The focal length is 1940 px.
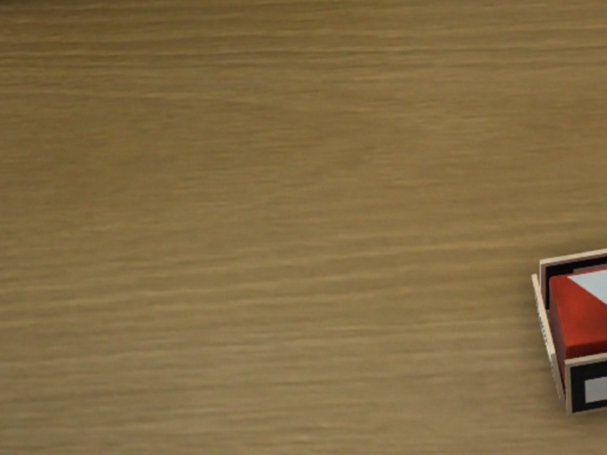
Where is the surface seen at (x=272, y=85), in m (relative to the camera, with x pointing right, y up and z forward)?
(-0.010, 0.048, 0.651)

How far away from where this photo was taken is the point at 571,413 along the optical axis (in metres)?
0.566

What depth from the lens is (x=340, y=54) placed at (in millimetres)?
656

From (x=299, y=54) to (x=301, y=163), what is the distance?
0.046 meters

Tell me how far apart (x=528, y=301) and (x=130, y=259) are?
0.127 meters

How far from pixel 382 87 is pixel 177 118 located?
0.227ft

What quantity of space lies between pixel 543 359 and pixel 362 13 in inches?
5.93

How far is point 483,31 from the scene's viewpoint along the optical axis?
2.149 ft

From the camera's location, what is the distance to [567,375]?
1.800 feet

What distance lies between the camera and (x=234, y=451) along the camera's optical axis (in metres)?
0.573

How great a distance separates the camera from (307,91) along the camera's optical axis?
0.648m

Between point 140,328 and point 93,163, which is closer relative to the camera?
point 140,328

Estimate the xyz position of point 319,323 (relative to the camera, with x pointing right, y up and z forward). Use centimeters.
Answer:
(0.5, -3.0, 59.5)

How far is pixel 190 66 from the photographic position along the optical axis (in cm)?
65.9

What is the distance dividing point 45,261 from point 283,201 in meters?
0.078

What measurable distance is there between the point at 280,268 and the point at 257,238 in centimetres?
1.4

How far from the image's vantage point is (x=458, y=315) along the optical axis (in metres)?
0.592

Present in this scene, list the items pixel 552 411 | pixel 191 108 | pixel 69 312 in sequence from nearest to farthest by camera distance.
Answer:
pixel 552 411 < pixel 69 312 < pixel 191 108

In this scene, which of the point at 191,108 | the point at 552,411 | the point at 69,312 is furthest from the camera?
the point at 191,108

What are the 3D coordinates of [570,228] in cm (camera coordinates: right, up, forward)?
(8.4, 0.0, 60.6)

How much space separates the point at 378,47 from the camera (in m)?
0.656

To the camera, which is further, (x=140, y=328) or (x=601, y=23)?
(x=601, y=23)

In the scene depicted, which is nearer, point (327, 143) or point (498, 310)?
point (498, 310)
